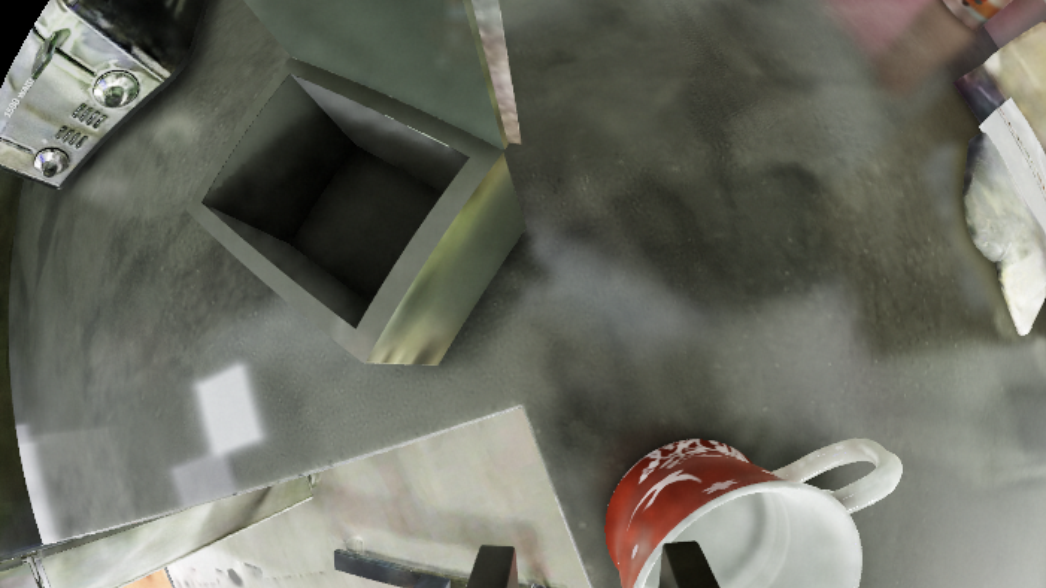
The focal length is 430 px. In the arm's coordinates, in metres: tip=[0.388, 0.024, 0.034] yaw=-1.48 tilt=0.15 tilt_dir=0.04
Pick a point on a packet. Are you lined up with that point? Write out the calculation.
Packet: pixel (1012, 160)
Going straight down, the gripper lands at: (577, 459)
Error right in the picture ≈ 0.356 m
Error up in the picture ≈ 0.209 m
Picture right, in the arm's axes = (cos(yaw), sin(yaw)) = (cos(-1.48), sin(-1.48)) = (0.091, -0.996)
Picture up, in the arm's axes = (-sin(yaw), cos(yaw)) = (0.996, 0.091)
Move = error right × picture right + error up × picture up = 0.356 × (0.091, -0.996) + 0.209 × (0.996, 0.091) = (0.241, -0.336) m
Goal = tip + move = (0.388, 0.024) + (0.241, -0.336) = (0.629, -0.312) m
Distance to move = √(0.241² + (-0.336)²) = 0.413 m
Lined up (within 0.02 m)? 0.413 ≥ 0.02, so no
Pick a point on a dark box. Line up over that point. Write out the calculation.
Dark box: pixel (327, 154)
Going straight down, the gripper lands at: (577, 459)
Error right in the picture ≈ -0.141 m
Error up in the picture ≈ 0.165 m
Picture right, in the arm's axes = (cos(yaw), sin(yaw)) = (cos(-1.48), sin(-1.48)) = (0.091, -0.996)
Picture up, in the arm's axes = (-sin(yaw), cos(yaw)) = (0.996, 0.091)
Move = error right × picture right + error up × picture up = -0.141 × (0.091, -0.996) + 0.165 × (0.996, 0.091) = (0.152, 0.155) m
Goal = tip + move = (0.388, 0.024) + (0.152, 0.155) = (0.540, 0.179) m
Distance to move = √(0.152² + 0.155²) = 0.217 m
Already lined up (within 0.02 m)? 0.217 ≥ 0.02, so no
